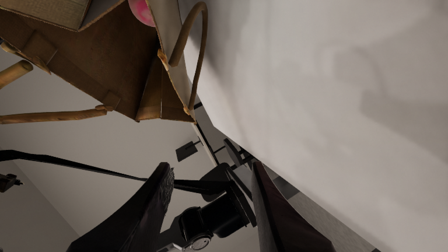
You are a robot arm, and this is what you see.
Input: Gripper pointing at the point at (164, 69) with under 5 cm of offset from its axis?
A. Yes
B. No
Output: B
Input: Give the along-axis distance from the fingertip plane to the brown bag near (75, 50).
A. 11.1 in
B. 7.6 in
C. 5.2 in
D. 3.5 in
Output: B
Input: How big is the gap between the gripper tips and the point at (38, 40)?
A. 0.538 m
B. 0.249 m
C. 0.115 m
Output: B
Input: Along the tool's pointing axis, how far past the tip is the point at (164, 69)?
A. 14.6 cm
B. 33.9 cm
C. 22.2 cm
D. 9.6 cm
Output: B
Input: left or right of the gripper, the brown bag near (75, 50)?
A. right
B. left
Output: B
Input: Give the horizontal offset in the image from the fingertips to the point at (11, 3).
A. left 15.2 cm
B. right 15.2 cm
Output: A
